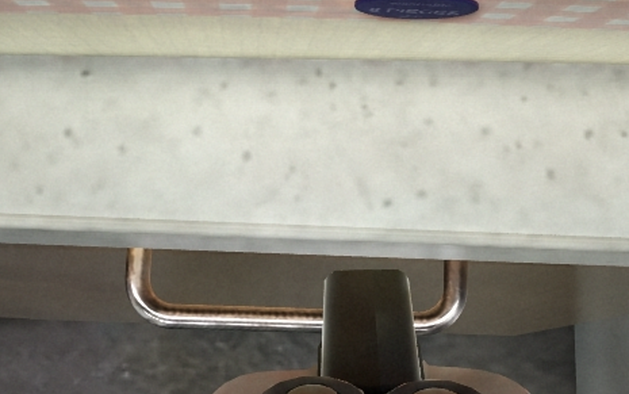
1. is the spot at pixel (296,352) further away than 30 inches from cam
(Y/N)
Y
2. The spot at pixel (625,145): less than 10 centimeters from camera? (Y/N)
N
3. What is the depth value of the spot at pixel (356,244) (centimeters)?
Depth: 23.7 centimeters.
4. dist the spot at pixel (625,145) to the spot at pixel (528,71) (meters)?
They're about 0.028 meters apart.
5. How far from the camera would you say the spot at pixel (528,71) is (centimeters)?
The depth is 23.9 centimeters.
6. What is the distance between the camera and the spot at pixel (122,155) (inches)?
9.1 inches.
